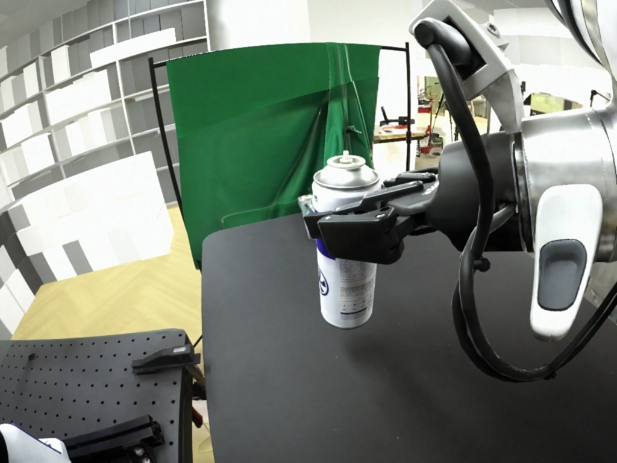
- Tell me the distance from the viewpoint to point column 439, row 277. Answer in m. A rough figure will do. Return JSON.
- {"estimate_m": 0.48}
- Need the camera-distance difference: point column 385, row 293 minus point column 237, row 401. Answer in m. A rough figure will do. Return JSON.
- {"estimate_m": 0.16}
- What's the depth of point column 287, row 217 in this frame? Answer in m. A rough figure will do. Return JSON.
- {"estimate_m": 0.74}
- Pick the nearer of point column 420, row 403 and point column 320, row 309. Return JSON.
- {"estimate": "point column 420, row 403"}
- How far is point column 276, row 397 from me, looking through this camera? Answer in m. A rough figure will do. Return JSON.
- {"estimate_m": 0.31}
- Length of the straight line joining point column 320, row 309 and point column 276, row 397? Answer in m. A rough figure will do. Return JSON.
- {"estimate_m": 0.17}
